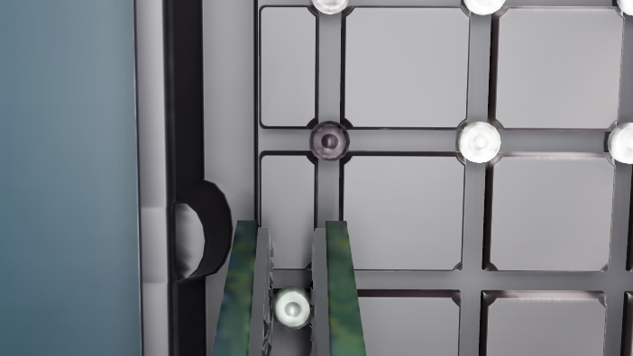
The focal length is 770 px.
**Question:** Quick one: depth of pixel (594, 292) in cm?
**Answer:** 17.2 cm

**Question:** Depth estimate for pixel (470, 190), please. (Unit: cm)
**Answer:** 17.0 cm

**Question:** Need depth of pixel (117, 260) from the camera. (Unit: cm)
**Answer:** 18.6 cm

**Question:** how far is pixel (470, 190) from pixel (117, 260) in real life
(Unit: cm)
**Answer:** 8.5 cm

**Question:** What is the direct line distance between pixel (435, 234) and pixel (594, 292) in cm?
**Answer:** 3.9 cm

